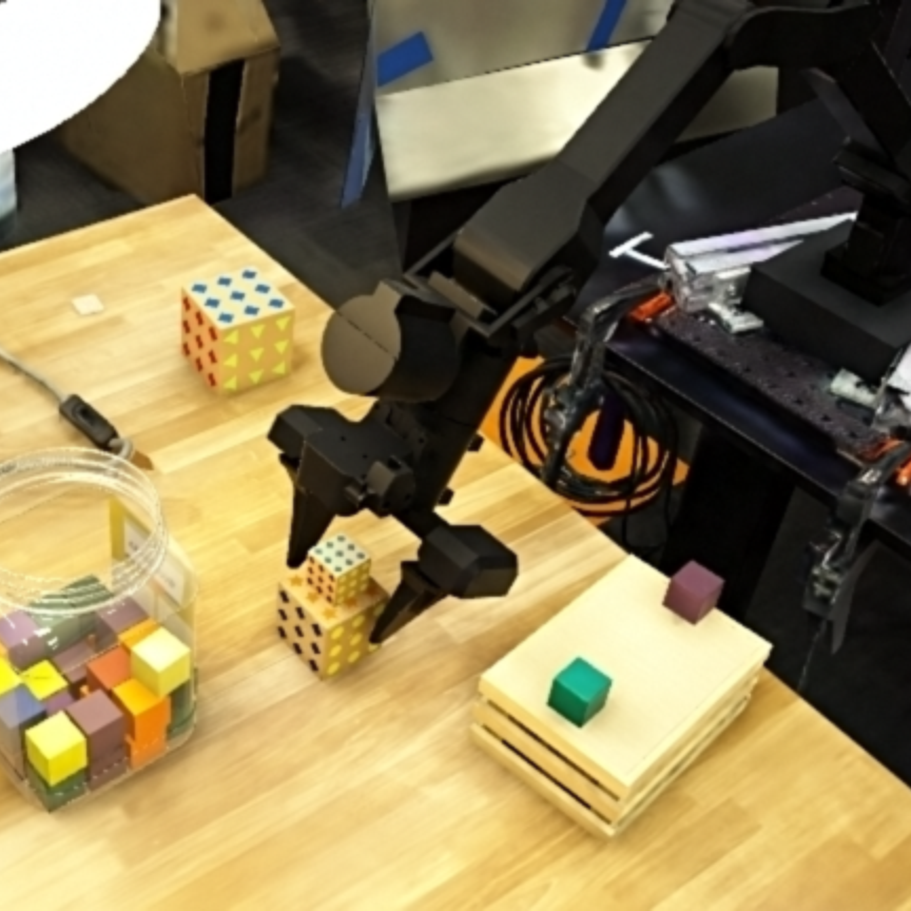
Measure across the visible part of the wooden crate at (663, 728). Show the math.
Actual span: about 14.8 cm
Endpoints: (525, 780), (685, 620)
Apparent span = sqrt((685 - 525)^2 + (780 - 620)^2) = 226 px
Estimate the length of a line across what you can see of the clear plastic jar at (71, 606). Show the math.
Actual span: about 20.8 cm
Endpoints: (46, 449), (101, 792)
Apparent span = sqrt((101 - 46)^2 + (792 - 449)^2) = 347 px
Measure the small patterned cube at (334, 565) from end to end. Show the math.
Actual span: about 4.3 cm
Endpoints: (315, 546), (361, 592)
Apparent span = sqrt((361 - 315)^2 + (592 - 546)^2) = 65 px
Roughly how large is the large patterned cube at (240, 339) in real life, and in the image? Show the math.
Actual span: about 9.5 cm
Endpoints: (222, 274), (254, 385)
Apparent span = sqrt((254 - 222)^2 + (385 - 274)^2) = 116 px
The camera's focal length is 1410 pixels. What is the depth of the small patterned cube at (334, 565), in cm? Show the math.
Distance from the camera = focal length * actual span / apparent span = 1410 * 4.3 / 65 = 93.3 cm
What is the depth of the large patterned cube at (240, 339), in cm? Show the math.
Distance from the camera = focal length * actual span / apparent span = 1410 * 9.5 / 116 = 115.5 cm
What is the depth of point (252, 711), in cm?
90.8
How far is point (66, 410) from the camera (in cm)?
110.4
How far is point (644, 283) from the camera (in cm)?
123.9
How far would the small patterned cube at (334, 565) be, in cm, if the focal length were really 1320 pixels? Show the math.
Distance from the camera = focal length * actual span / apparent span = 1320 * 4.3 / 65 = 87.3 cm
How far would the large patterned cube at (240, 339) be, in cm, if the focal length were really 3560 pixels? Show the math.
Distance from the camera = focal length * actual span / apparent span = 3560 * 9.5 / 116 = 291.6 cm
